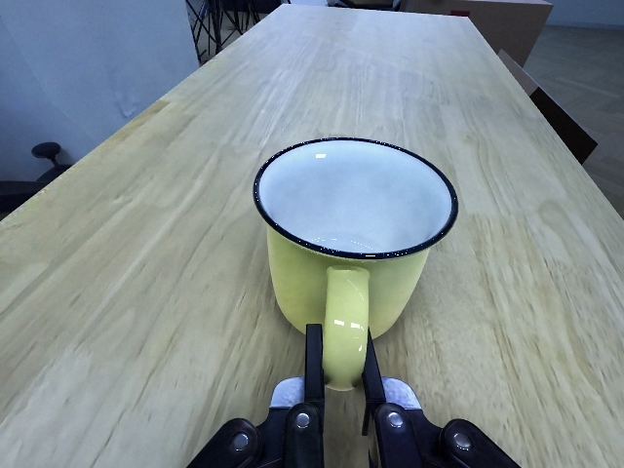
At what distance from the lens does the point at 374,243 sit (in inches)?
8.45

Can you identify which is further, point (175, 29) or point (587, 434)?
point (175, 29)

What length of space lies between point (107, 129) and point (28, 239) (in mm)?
1204

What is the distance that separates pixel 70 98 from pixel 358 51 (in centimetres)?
100.9

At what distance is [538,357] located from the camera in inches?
7.07

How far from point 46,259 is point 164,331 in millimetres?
114

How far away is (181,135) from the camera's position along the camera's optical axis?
0.343m

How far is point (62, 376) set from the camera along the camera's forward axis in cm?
16.4

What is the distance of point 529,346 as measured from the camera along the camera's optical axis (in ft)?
0.603

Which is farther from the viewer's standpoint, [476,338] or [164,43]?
[164,43]

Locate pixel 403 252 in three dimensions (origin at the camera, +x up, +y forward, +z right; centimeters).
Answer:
(-0.7, 11.3, 3.4)

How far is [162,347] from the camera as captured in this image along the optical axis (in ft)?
0.578

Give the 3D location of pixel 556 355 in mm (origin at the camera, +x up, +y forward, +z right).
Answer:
(-72, 181, 146)

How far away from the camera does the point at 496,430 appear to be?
0.153m

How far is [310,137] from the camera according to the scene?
0.348 meters

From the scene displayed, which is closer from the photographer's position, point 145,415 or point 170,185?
point 145,415

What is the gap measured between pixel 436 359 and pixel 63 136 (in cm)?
134.0
